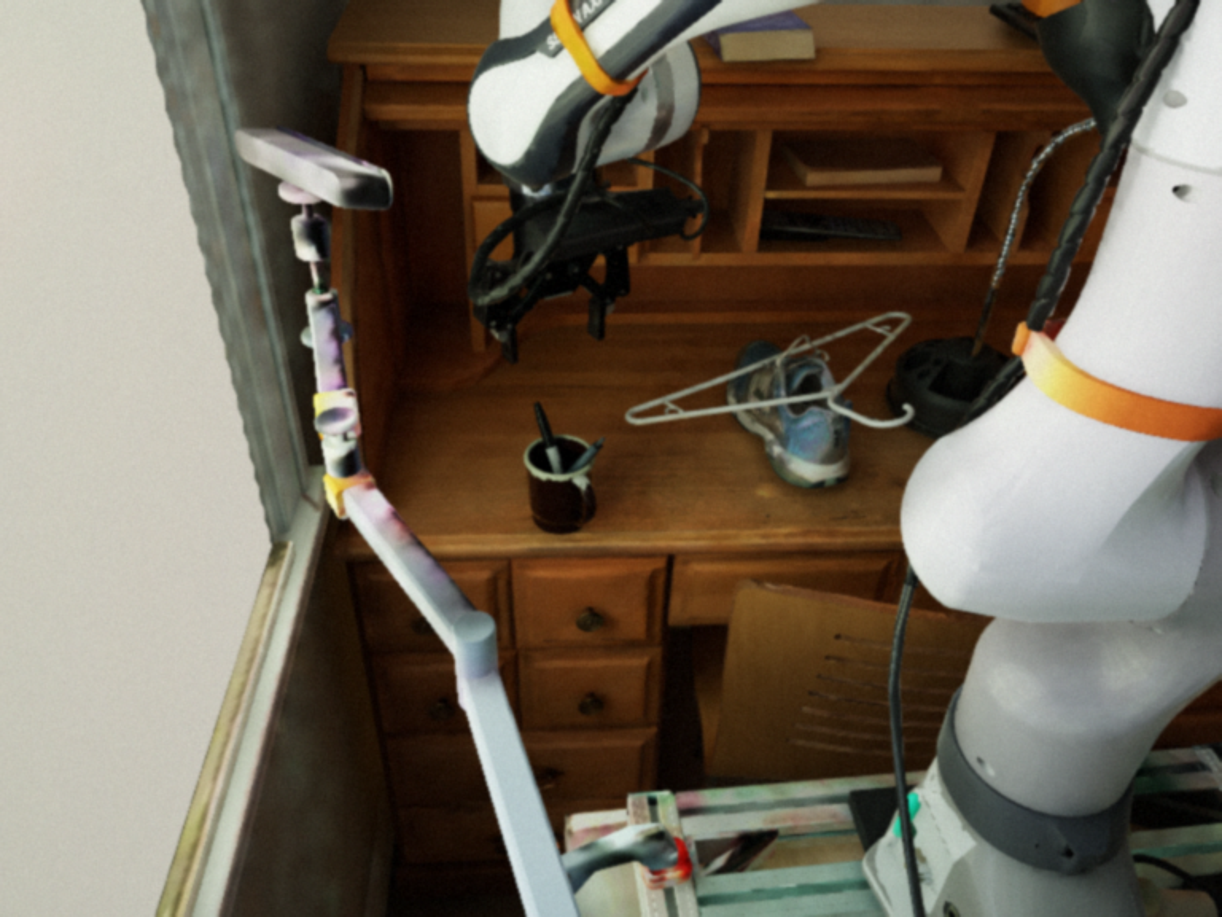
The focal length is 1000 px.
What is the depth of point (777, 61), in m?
1.090
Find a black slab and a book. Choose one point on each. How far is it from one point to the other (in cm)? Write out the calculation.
Black slab: pixel (815, 233), depth ≈ 129.5 cm
Book: pixel (874, 161), depth ≈ 126.5 cm
Gap across the image ≈ 10.8 cm
Depth gap = 129.5 - 126.5 = 3.0 cm
Distance = √(gap across the image² + depth gap²) = √(10.8² + 3.0²) = 11.2 cm
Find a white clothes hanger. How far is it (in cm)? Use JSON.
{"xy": [831, 390], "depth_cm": 113.6}
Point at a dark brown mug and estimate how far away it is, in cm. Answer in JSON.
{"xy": [562, 510], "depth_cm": 105.2}
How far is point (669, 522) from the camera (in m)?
1.101
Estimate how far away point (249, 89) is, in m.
0.901
